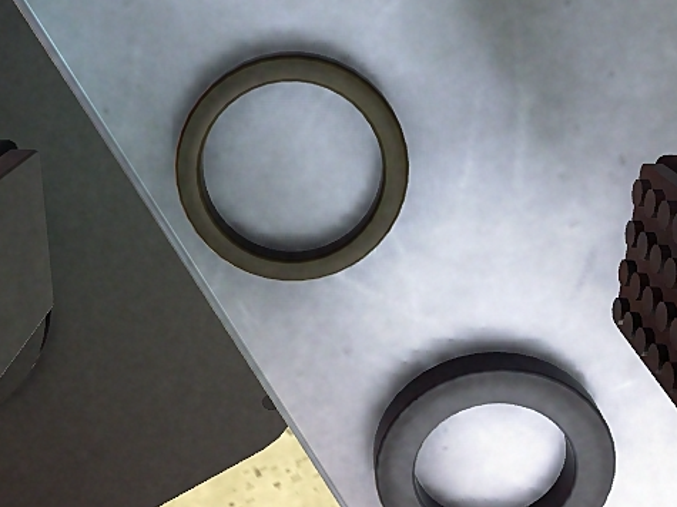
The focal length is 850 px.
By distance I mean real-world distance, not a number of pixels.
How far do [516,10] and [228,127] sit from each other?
4.6 centimetres

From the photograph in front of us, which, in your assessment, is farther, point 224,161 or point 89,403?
point 89,403

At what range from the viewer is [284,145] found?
0.134 metres

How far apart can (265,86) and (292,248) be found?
0.027m

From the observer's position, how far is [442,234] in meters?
0.140

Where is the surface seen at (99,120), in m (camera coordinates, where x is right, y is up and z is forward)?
(-0.037, 0.021, 0.132)

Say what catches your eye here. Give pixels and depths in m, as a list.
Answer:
- thick dark grey ring (485, 380): 0.142 m

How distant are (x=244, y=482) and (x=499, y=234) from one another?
101.3 cm

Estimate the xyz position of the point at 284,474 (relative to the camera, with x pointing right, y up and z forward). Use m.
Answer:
(-0.070, -0.286, 1.093)

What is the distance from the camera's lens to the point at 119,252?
1.833 feet

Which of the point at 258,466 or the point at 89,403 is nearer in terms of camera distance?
the point at 89,403

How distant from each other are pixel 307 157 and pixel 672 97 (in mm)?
55

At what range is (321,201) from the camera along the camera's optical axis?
0.137 metres

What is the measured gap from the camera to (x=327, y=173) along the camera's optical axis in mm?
136

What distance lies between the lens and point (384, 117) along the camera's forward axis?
128 millimetres

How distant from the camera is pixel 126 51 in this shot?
12.8 centimetres

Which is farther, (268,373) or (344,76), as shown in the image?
(268,373)

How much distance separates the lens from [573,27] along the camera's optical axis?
12.9 cm
